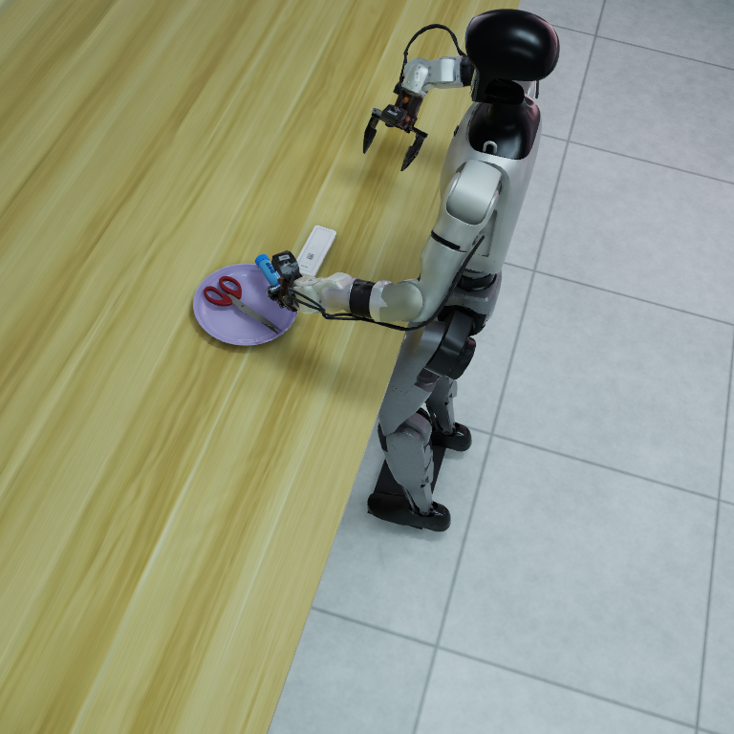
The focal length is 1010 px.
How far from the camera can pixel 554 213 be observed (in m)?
3.139

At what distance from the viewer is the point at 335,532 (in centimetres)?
166.1

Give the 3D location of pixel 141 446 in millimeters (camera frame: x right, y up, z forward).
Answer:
(-384, -136, 1723)

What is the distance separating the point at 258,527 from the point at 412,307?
43.8cm

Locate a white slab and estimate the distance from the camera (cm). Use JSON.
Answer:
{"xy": [326, 235], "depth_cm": 202.0}

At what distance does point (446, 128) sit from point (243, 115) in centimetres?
45.2

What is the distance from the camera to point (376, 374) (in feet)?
6.066

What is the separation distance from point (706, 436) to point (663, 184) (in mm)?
951

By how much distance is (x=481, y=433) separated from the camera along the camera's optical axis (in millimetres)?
2648

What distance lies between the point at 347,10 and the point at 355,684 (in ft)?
5.237

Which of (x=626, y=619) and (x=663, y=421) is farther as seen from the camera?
(x=663, y=421)

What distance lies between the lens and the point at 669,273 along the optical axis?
9.940ft

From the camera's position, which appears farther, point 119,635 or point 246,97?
point 246,97

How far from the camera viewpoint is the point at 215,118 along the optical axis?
87.04 inches

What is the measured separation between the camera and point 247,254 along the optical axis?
78.40 inches

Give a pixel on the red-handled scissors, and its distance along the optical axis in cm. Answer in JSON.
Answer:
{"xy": [265, 321], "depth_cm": 187.2}

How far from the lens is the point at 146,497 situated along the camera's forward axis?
1.668 metres

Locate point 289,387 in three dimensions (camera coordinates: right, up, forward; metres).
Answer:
(-0.140, -0.037, 1.817)
